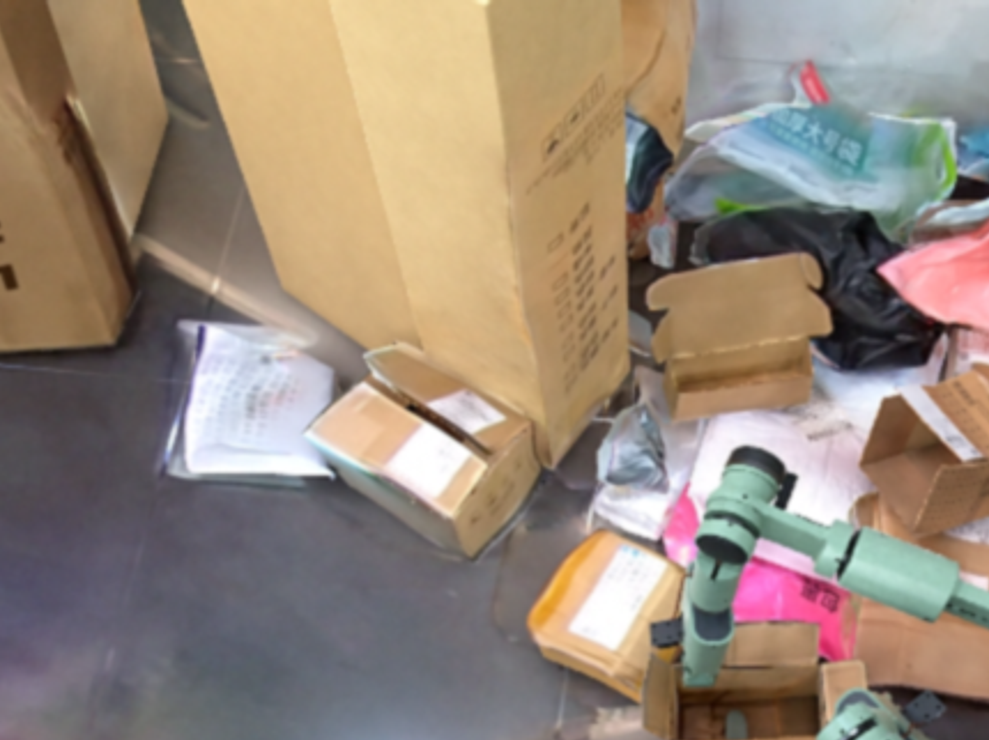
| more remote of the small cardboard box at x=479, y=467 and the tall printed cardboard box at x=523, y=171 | The small cardboard box. |
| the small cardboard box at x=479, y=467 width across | 0.28m. |
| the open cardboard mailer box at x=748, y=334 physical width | 0.23m. |
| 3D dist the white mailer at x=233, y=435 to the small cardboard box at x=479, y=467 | 0.39m. |
